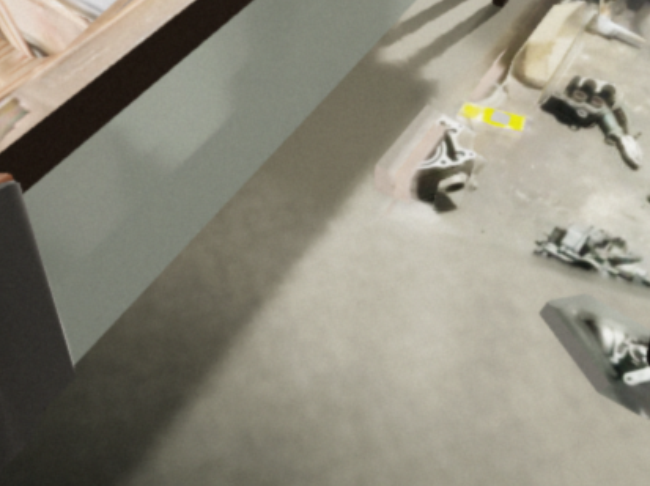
The side of the gripper that the spot at [43, 22] is on is the left.
To line the gripper up with the spot at [43, 22] in its own frame, it must move 0.6 inches up.
Measured along the approach axis, the fingertips are short of the spot at [43, 22] by 9.6 inches.
